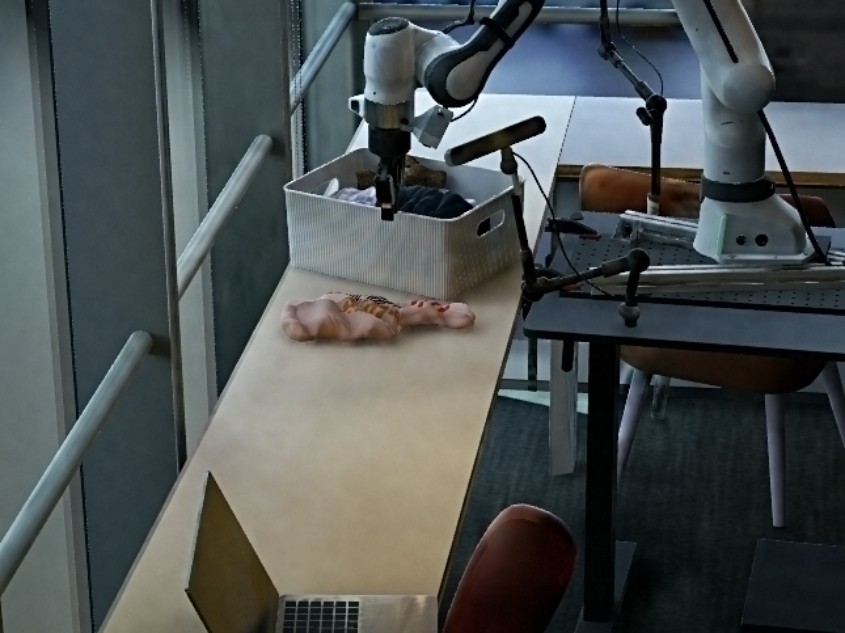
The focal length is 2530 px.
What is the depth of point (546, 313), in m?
4.518
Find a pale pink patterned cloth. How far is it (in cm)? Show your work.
Position in the image: (299, 326)
Edge pixels: (281, 316), (475, 316)
Span in the image = 475 - 281 = 194 px
True span ≈ 34.4 cm
Depth = focal length * true span / span in the image = 2530 * 34.4 / 194 = 448.6 cm
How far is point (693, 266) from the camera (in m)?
4.577
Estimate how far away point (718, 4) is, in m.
4.403
